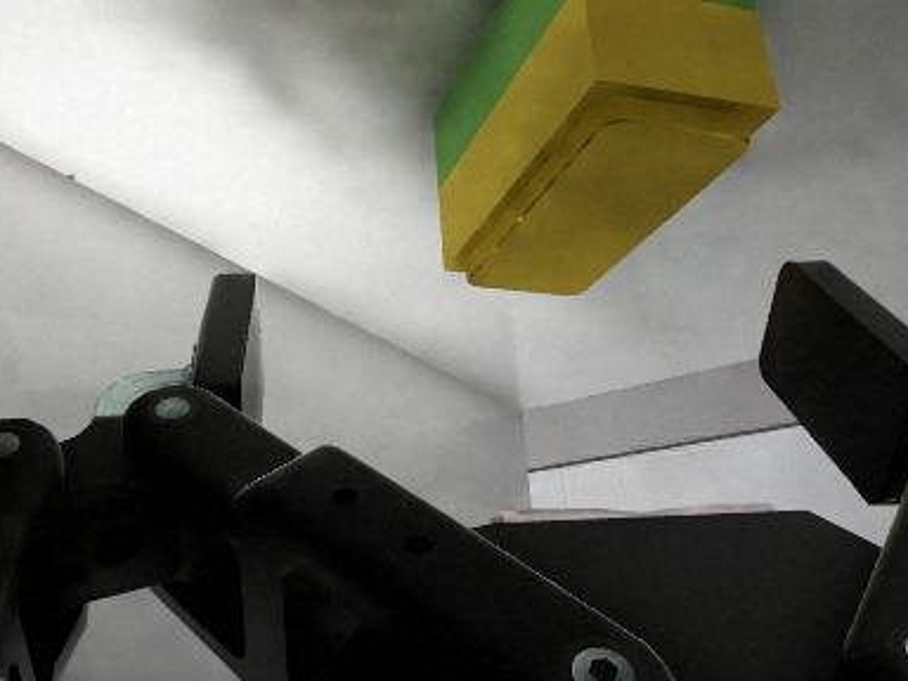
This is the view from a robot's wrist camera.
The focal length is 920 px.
Q1. How much should the hand move in the plane at right angles to the fingers to point right at the green block near (519, 31) (cm)?
A1. Correction is 0.4 centimetres right and 3.9 centimetres up.

Q2. side-to-side offset of the spot at (76, 169) from fingertips
Report lengths in cm.
A2. For the spot at (76, 169): 9.0 centimetres left.

Q3. does the gripper's pointing line pass within 5 centimetres of the spot at (419, 476)
(Y/N)
A3. N

Q4. Tell me whether the spot at (871, 147) is left or right of the end effector.
A4. Right, that's it.

Q5. Along the viewing direction, how far away is the green block near (519, 31) (cm)?
A5. Close to 16.4 centimetres.

Q6. Camera distance of the spot at (871, 147) (cm)?
A6. The depth is 22.3 centimetres.

